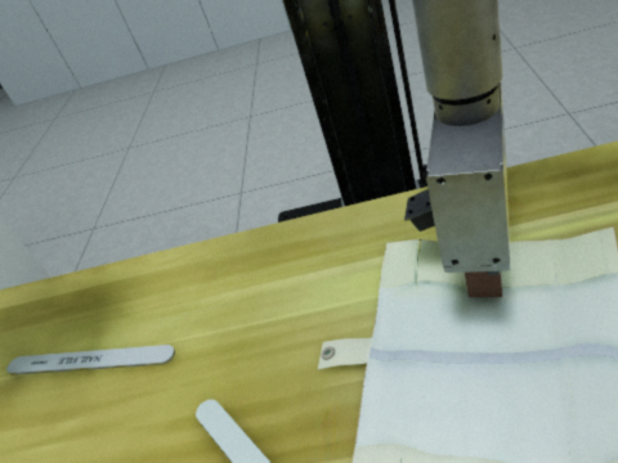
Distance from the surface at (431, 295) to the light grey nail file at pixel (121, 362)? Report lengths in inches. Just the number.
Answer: 11.2
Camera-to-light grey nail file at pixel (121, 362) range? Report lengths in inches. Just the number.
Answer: 19.8
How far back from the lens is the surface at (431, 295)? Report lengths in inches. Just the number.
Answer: 18.1
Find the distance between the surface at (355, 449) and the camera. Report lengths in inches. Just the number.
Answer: 14.9
